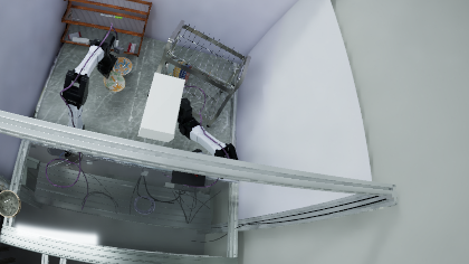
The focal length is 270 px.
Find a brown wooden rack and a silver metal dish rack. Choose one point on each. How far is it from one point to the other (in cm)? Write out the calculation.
Brown wooden rack: pixel (125, 29), depth ≈ 141.0 cm
Silver metal dish rack: pixel (203, 36), depth ≈ 135.9 cm
Gap in the image plane ≈ 46.5 cm
Depth gap = 141.0 - 135.9 = 5.1 cm
Total distance = √(gap in the image plane² + depth gap²) = √(46.5² + 5.1²) = 46.8 cm
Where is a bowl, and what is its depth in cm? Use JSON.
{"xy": [10, 203], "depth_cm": 93.5}
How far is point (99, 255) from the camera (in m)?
1.084
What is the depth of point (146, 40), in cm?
162.6
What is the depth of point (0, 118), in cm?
33.6
